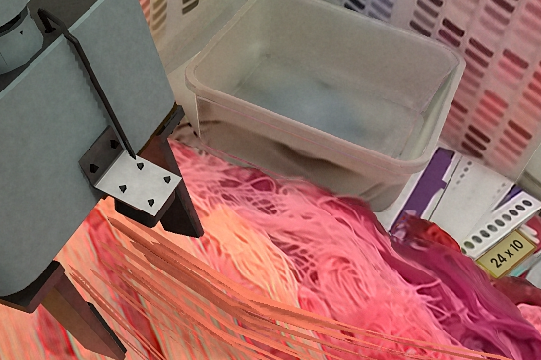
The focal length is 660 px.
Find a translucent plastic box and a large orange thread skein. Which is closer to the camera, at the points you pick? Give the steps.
Translucent plastic box: pixel (349, 127), depth ≈ 75.7 cm
Large orange thread skein: pixel (156, 255), depth ≈ 46.6 cm
Comparison: 46.6 < 75.7
Answer: large orange thread skein
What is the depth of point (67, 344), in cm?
50.8
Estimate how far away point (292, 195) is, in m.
0.632
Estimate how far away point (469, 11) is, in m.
0.703
